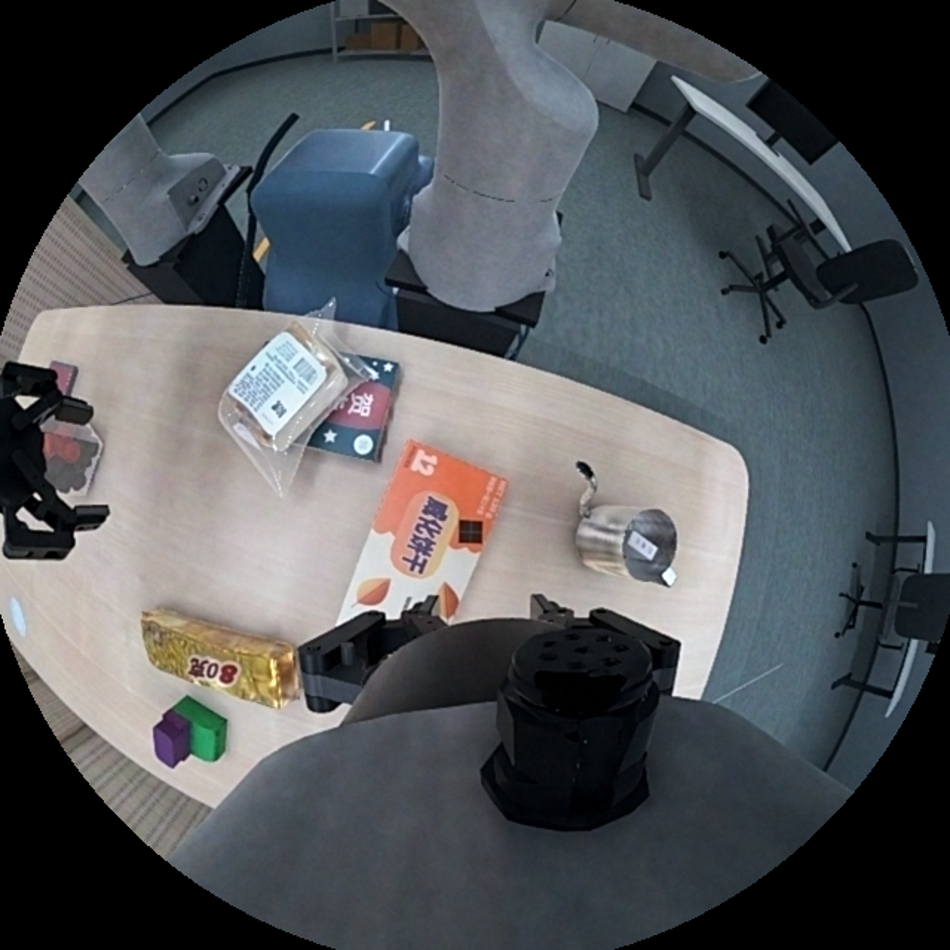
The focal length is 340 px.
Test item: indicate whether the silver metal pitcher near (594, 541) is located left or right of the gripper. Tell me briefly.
Should be right.

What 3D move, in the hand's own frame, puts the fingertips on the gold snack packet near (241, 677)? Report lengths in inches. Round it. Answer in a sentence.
Shift 9 in to the left, 4 in down and 2 in forward.

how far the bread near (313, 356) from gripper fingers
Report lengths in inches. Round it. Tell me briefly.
approx 9 in

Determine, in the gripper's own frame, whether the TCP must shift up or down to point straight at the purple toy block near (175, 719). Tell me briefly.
It's down.

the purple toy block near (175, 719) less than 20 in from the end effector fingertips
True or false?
true

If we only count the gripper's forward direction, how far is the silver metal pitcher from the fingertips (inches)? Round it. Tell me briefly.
4 in.

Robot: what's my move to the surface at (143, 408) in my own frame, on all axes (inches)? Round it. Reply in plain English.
16 in to the left, 7 in up and 2 in forward in the gripper frame.

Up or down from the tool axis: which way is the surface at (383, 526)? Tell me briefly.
Move up.

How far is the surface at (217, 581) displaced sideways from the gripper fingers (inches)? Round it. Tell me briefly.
About 11 in to the left.

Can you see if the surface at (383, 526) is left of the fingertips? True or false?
true

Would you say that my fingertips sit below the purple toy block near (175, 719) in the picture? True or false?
False.

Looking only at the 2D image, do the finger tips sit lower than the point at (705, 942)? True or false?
False.

